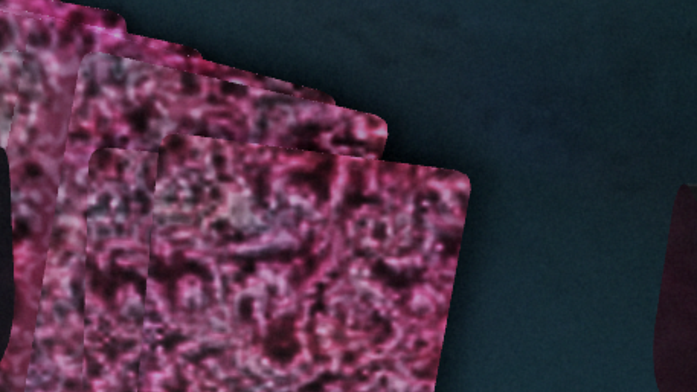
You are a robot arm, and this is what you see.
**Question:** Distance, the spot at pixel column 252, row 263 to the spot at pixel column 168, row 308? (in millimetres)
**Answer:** 19

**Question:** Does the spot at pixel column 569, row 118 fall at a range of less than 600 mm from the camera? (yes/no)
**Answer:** Yes

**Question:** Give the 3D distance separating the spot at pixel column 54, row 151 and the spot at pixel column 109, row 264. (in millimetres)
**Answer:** 24

